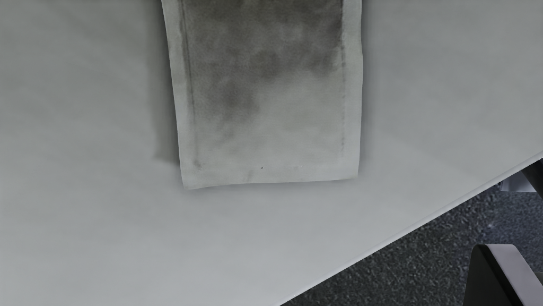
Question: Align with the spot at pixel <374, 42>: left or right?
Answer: Right.

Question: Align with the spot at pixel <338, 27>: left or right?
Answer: Right.

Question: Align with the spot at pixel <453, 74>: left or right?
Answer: Right.

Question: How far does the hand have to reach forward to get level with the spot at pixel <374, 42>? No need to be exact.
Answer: 9 cm.

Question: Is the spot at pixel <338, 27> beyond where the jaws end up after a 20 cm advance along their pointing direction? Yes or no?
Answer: No.

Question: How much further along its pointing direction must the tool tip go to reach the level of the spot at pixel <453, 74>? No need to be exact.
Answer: 9 cm.

